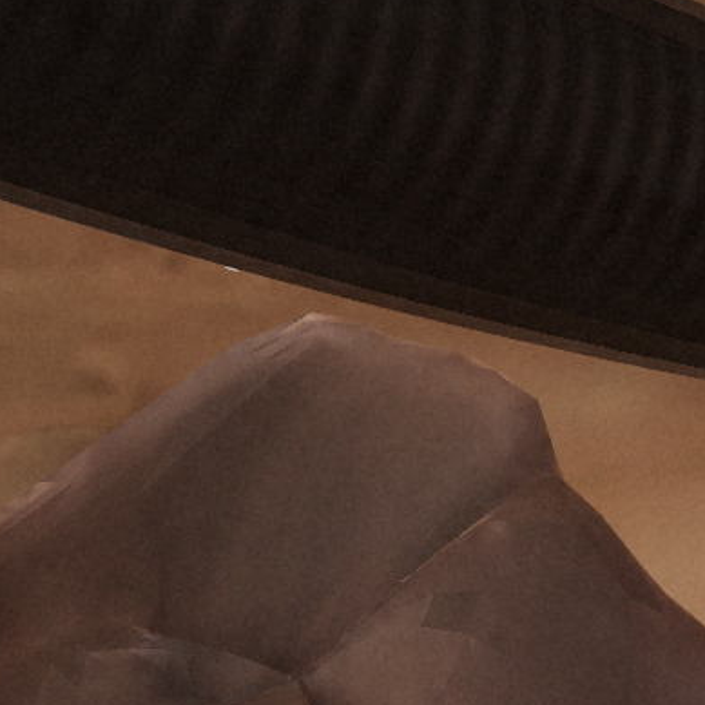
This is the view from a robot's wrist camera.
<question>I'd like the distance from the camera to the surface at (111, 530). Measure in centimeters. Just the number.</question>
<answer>8.2</answer>
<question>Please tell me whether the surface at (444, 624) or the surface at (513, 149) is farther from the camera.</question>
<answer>surface at (513, 149)</answer>
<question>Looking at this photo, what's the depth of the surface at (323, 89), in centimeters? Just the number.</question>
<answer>12.2</answer>
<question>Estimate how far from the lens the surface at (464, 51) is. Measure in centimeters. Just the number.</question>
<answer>12.8</answer>
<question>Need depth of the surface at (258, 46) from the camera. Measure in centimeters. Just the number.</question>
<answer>11.8</answer>
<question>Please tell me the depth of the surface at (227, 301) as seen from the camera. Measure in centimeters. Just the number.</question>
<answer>23.5</answer>
